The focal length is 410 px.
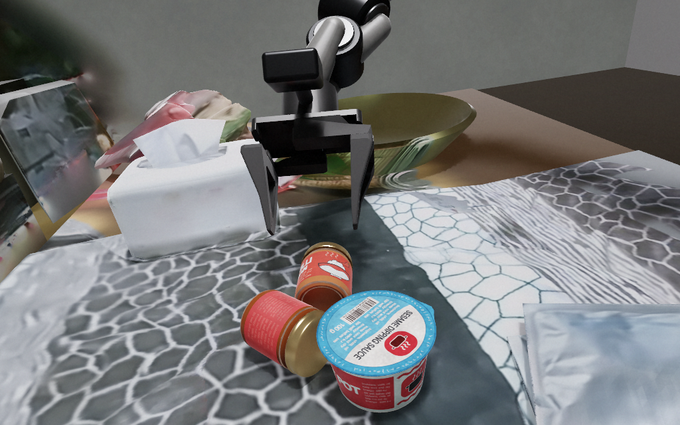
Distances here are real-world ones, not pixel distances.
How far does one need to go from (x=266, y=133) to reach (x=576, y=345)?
0.991 feet

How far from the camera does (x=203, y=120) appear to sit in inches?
20.01

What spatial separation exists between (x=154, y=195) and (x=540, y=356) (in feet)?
1.307

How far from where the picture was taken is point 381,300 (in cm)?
30.7

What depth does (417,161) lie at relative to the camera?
24.87 inches

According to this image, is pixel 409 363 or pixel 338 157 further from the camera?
pixel 338 157

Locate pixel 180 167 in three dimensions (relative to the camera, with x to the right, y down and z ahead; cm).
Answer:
(-18.9, -5.3, 48.7)

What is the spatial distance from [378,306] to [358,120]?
0.164m

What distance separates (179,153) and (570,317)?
1.473 feet

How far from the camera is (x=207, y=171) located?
46.3cm

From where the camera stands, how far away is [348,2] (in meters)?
0.427

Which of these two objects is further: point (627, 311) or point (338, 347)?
point (627, 311)

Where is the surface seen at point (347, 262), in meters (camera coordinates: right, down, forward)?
(0.007, 0.046, 0.375)

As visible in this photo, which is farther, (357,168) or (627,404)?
(357,168)

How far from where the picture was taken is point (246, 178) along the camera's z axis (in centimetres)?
46.3

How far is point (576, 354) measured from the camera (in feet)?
0.860

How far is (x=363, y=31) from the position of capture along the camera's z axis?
428mm
